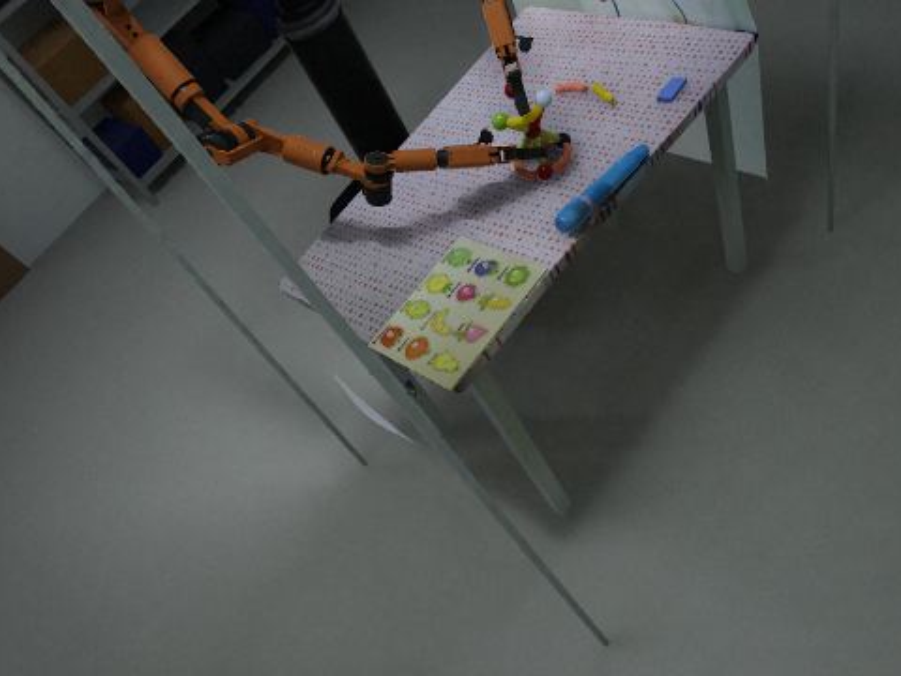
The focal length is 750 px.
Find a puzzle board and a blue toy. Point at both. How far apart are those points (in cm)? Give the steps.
Puzzle board: pixel (425, 368), depth ~ 137.3 cm
Blue toy: pixel (607, 183), depth ~ 143.7 cm
Gap across the image ~ 49.1 cm
Depth gap = 143.7 - 137.3 = 6.4 cm
Total distance = sqrt(gap across the image**2 + depth gap**2) = sqrt(49.1**2 + 6.4**2) = 49.5 cm
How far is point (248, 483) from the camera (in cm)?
234.9
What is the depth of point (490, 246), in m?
1.491
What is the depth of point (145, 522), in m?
2.407
